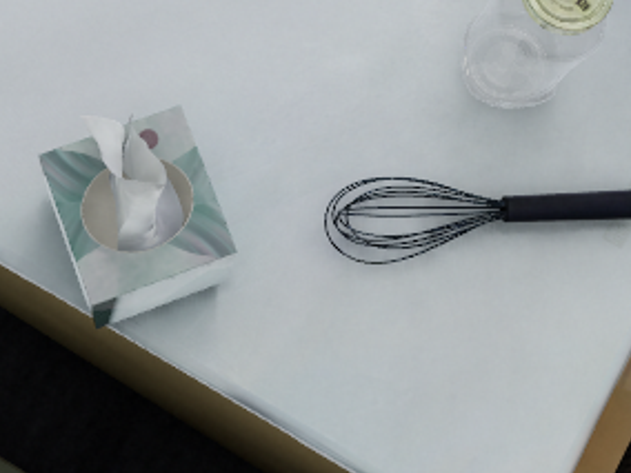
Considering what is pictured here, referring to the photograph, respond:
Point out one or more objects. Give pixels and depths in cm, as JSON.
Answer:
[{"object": "clear jar", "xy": [534, 67], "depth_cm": 102.4}, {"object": "tissue", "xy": [154, 218], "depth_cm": 93.2}]

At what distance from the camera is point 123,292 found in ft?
3.053

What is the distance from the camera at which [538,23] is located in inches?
38.34

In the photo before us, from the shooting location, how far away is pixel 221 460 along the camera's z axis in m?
1.720

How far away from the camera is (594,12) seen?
972 mm

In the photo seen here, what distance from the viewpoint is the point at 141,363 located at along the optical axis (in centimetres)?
132.9

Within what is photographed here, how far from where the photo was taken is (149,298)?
1001 mm

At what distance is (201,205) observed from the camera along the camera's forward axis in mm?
950
